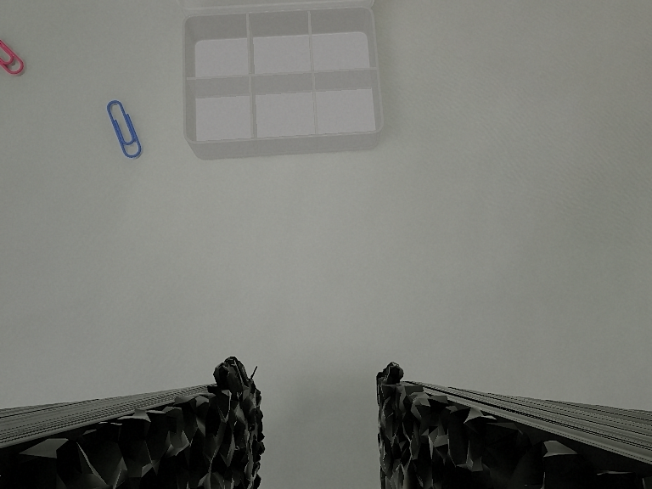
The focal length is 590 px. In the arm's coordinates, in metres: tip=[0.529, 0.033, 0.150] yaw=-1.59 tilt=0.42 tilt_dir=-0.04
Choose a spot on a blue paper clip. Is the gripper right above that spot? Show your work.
Blue paper clip: pixel (117, 131)
Where the gripper would land: (318, 395)
Gap right in the image ≈ -0.085 m
Gap up in the image ≈ 0.108 m
Image right, in the arm's axes = (cos(yaw), sin(yaw)) = (cos(-1.59), sin(-1.59)) = (-0.019, -1.000)
Image up, in the arm's axes = (-sin(yaw), cos(yaw)) = (1.000, -0.019)
Move = gap right · image right + gap up · image up = -0.085 · (-0.019, -1.000) + 0.108 · (1.000, -0.019) = (0.110, 0.083) m
New position = tip + move = (0.529, 0.033) + (0.110, 0.083) = (0.639, 0.116) m
Length of the move = √(0.110² + 0.083²) = 0.138 m
Lined up (within 0.02 m)? 0.138 ≥ 0.02, so no
